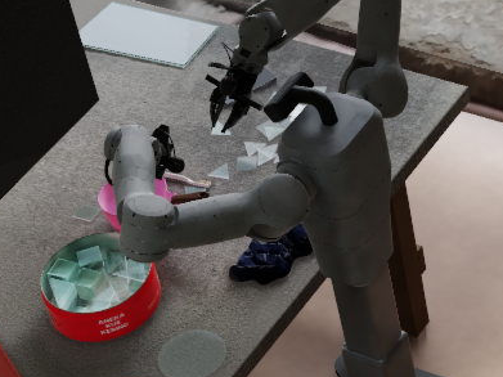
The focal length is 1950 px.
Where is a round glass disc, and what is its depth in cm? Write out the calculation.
Location: (185, 348)
Endpoints: (158, 355), (226, 355)
Size in the image = 226 − 158 = 68 px
Actual size ≈ 15.3 cm
Distance from the camera = focal length × actual size ÷ size in the image = 1950 × 15.3 ÷ 68 = 438.8 cm
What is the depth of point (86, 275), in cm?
446.2
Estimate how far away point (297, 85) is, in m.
4.060
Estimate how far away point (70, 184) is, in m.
4.793
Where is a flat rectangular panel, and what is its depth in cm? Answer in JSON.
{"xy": [180, 35], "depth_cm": 517.3}
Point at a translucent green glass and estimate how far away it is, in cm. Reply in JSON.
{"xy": [57, 272], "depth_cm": 444.9}
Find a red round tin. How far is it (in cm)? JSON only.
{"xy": [75, 330], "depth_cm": 436.3}
